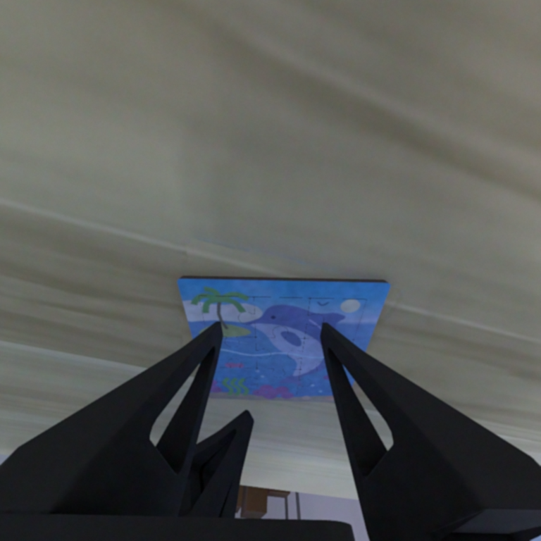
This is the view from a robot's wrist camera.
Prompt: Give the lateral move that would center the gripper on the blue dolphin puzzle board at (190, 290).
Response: 2.3 inches left

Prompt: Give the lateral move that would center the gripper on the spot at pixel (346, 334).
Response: 2.4 inches right

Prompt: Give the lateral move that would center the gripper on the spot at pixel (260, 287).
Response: 0.3 inches left

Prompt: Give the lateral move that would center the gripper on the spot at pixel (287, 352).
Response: 0.6 inches right

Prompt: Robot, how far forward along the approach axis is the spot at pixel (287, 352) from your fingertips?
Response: 0.5 inches

